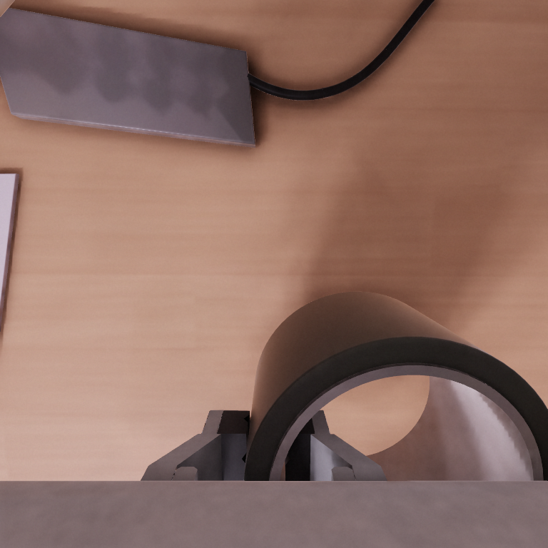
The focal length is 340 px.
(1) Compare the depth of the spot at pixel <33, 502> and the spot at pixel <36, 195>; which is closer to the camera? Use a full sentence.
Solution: In this photo, of the spot at pixel <33, 502> and the spot at pixel <36, 195>, the one closer to the camera is the spot at pixel <33, 502>.
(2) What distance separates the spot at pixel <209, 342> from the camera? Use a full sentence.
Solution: The spot at pixel <209, 342> lies at roughly 19.3 centimetres from the camera.
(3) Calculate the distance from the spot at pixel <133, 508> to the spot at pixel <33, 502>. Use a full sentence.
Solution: The segment joining the spot at pixel <133, 508> and the spot at pixel <33, 502> has a length of 2.1 centimetres.
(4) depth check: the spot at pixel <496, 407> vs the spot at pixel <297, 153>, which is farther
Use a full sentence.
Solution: Measured from the camera, the farther of the spot at pixel <496, 407> and the spot at pixel <297, 153> is the spot at pixel <297, 153>.
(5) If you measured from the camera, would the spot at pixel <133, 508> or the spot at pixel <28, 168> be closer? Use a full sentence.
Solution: Between the spot at pixel <28, 168> and the spot at pixel <133, 508>, the nearer to the camera turns out to be the spot at pixel <133, 508>.
